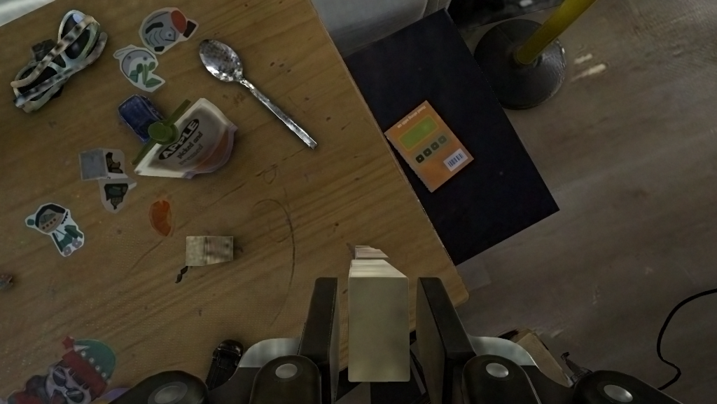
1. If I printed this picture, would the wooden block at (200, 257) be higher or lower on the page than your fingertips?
Higher
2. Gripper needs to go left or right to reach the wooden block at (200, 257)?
left
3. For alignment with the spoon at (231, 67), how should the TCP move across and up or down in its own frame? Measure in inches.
left 5.8; up 3.9
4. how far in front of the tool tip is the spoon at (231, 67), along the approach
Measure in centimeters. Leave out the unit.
32.8
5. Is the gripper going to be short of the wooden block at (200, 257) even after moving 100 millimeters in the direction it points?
Yep
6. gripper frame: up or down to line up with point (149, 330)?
down
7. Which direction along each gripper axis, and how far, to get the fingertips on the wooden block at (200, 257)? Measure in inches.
left 5.5; down 2.6; forward 7.5
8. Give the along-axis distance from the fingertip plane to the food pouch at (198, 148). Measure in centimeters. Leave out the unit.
22.9
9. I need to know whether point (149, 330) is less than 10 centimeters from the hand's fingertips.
Nope
